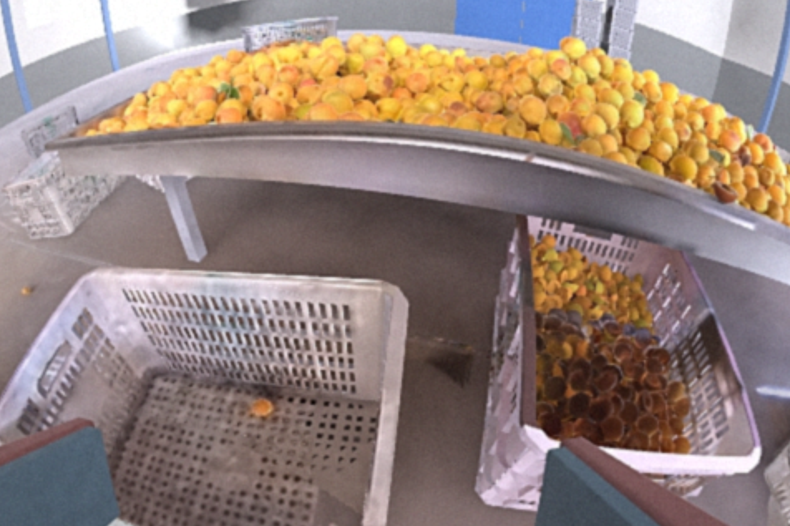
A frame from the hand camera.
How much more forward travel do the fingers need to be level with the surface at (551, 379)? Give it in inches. 14.6
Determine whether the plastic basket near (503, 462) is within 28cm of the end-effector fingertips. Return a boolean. false
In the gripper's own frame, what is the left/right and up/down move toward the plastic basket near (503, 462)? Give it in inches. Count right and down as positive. 6.4, 6.6
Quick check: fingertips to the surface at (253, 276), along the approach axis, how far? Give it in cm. 40.6
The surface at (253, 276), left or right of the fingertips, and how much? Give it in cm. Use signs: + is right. -15.3
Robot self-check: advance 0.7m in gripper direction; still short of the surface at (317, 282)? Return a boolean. false
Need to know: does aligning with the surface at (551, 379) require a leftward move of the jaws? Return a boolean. false
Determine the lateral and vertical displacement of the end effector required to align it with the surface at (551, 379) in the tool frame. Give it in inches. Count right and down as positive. 9.3, 3.1
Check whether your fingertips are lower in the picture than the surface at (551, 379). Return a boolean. true
